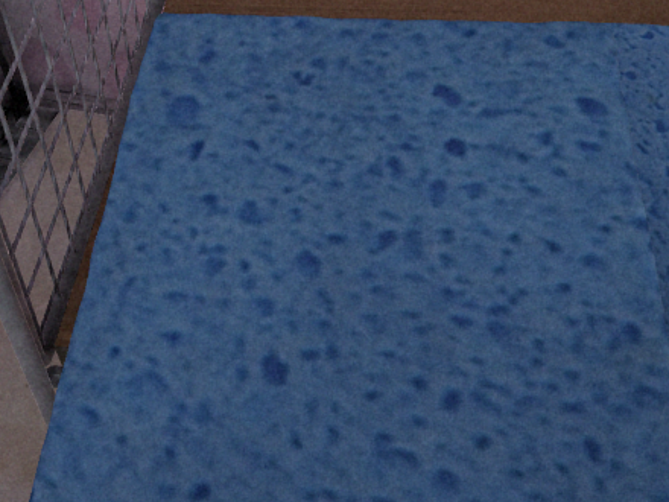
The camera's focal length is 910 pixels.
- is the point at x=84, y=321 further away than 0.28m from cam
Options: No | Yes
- No
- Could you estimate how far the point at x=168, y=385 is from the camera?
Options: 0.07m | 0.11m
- 0.11m
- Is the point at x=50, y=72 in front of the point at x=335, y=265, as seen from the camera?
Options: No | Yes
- No
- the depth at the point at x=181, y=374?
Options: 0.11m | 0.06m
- 0.11m
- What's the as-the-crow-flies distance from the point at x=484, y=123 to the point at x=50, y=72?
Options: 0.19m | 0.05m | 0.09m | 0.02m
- 0.09m
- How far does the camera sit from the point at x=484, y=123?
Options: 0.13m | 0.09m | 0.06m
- 0.13m
